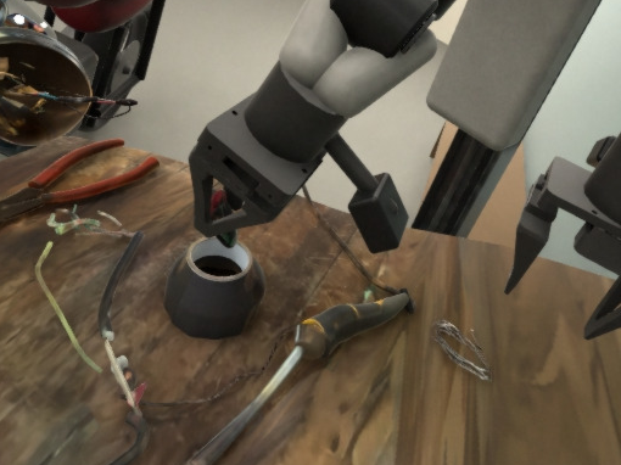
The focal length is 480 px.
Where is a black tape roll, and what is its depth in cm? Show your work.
Location: (228, 296)
Endpoints: (166, 279), (263, 298)
Span in the image = √((263 − 166)² + (298 − 279)²) = 99 px
Physical span ≈ 7.8 cm
Distance = focal length × physical span / span in the image = 480 × 7.8 / 99 = 37.8 cm
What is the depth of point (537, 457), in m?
0.40
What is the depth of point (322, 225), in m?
0.55
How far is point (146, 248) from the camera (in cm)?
44.3
